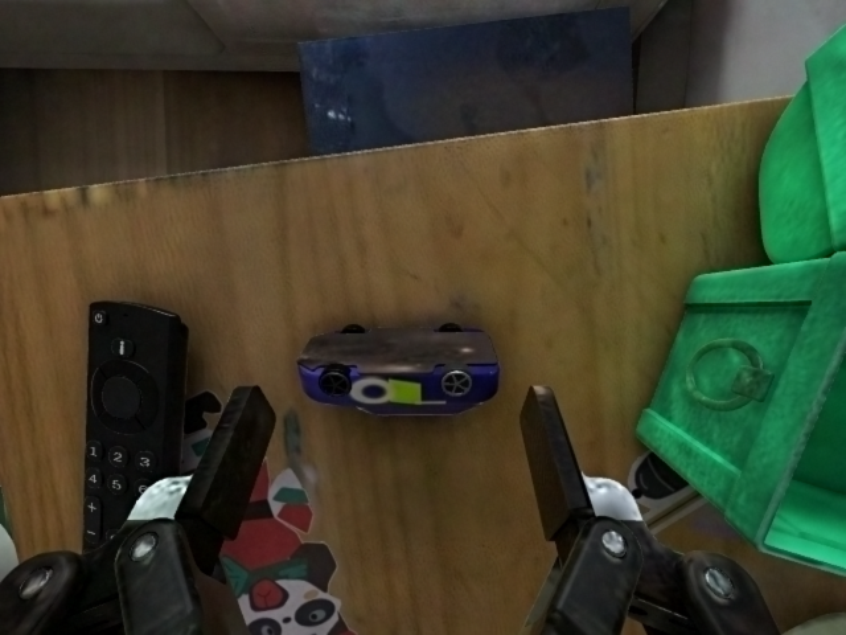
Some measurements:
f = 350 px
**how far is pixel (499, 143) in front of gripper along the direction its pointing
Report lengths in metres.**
Around 0.066 metres forward.

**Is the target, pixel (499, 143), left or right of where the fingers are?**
Pretty sure it's right.

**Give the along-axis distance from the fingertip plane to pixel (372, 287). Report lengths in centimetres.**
3.2 centimetres forward.

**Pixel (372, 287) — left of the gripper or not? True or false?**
true

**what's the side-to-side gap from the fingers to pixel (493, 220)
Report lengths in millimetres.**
37 millimetres to the right, approximately.

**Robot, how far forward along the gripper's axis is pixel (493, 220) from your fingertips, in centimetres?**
That'd be 4.8 centimetres.

